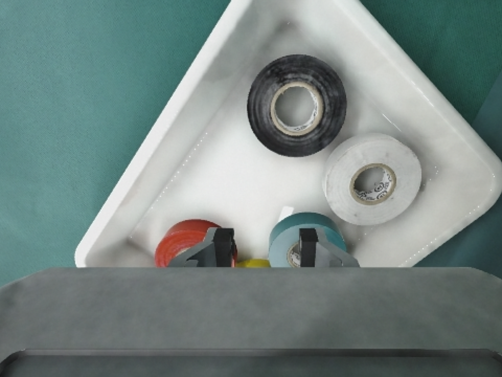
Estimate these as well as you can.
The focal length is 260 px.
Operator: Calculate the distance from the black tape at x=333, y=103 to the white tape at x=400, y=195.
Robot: 95 millimetres.
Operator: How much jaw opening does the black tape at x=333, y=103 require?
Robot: 71 millimetres.
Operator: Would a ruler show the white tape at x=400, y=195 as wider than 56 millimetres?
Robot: Yes.
